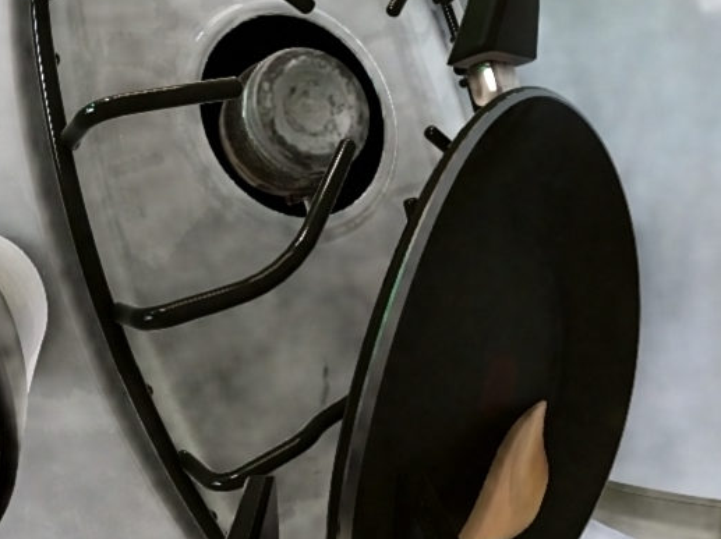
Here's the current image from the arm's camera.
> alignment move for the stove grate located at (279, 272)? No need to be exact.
1 in left; 2 in up
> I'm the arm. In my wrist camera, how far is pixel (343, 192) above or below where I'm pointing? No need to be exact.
4 in up
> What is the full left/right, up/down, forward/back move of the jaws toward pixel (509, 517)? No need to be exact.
3 in right; 3 in down; 3 in forward
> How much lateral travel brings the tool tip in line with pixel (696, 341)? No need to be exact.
12 in right
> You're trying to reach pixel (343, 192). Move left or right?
Right
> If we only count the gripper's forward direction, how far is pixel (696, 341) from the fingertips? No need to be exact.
6 in
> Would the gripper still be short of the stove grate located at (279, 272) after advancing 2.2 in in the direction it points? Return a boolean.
False
